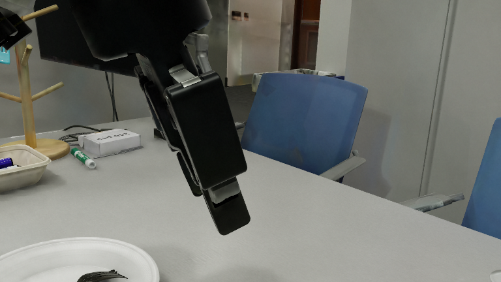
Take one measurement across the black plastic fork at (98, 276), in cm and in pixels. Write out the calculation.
True size ≈ 5.3 cm
Opposite edges: (80, 276), (125, 276)
Size in the image = 125 − 80 = 45 px
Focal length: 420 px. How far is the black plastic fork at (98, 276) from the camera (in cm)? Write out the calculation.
Depth = focal length × true size ÷ size in the image = 420 × 5.3 ÷ 45 = 49.5 cm
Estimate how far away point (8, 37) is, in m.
0.211
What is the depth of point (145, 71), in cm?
27.5
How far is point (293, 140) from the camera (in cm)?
152.5
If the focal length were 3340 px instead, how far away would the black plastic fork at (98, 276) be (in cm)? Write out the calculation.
Depth = focal length × true size ÷ size in the image = 3340 × 5.3 ÷ 45 = 393.4 cm
